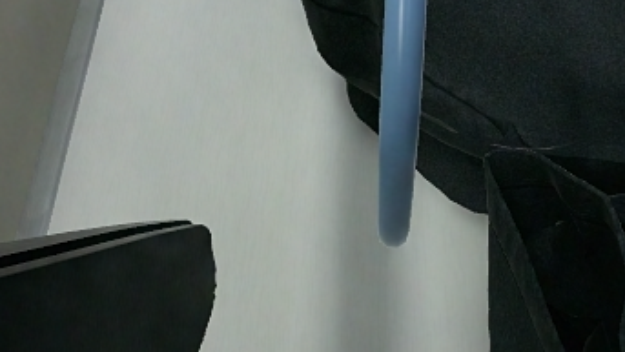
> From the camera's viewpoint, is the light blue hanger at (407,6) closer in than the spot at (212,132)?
Yep.
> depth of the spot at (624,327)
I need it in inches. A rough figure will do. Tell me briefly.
Close to 10 inches.
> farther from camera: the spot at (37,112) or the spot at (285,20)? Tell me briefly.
The spot at (37,112), I'd say.
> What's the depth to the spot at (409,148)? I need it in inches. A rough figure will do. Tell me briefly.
About 3 inches from the camera.
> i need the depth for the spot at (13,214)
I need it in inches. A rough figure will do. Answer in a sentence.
That's 23 inches.
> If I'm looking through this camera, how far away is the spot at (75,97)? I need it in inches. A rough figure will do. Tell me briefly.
24 inches or so.
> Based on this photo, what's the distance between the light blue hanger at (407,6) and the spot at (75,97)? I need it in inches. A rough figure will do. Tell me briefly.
roughly 22 inches
